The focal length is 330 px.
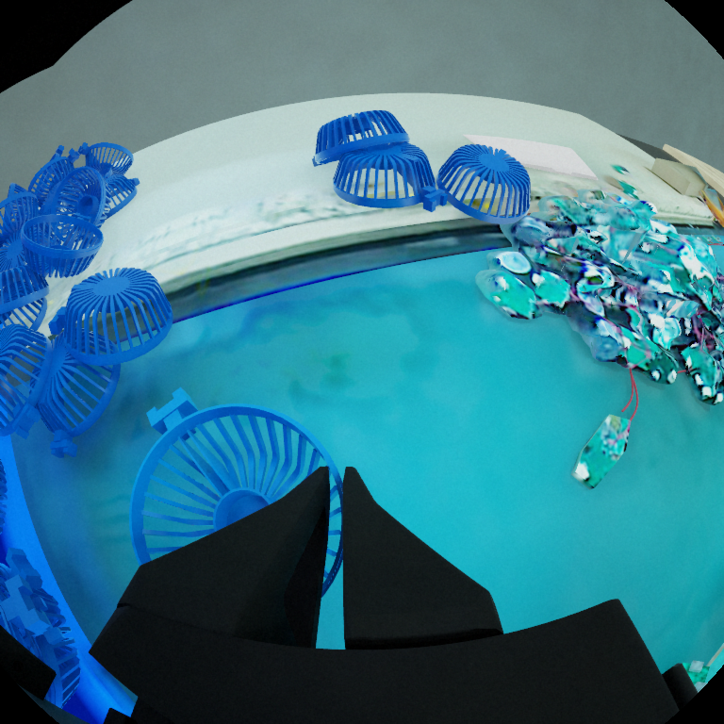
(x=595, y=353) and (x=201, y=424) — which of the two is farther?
(x=595, y=353)

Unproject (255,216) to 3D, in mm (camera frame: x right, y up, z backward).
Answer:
(-84, 115, -230)

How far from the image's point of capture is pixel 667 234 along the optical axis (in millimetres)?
181

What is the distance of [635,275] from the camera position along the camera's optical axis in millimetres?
181

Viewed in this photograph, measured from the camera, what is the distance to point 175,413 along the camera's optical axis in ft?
0.388

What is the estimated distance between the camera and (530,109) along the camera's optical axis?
1.659 feet

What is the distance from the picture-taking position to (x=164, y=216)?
0.823 ft

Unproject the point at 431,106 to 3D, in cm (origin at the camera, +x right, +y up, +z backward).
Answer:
(12.1, 44.6, -43.8)

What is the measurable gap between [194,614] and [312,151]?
0.387 meters

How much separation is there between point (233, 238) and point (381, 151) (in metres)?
0.133

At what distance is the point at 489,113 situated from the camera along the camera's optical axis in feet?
1.423

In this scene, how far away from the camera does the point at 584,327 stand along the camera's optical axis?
178 mm

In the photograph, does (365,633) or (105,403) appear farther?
(105,403)

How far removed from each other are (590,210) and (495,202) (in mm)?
87

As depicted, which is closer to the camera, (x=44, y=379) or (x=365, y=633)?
(x=365, y=633)

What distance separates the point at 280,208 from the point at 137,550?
0.795 feet

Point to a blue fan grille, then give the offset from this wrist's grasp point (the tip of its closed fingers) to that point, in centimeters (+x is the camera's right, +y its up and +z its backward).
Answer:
(176,419), offset (-6.7, 1.8, -1.0)

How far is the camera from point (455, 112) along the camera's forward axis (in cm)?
41.9
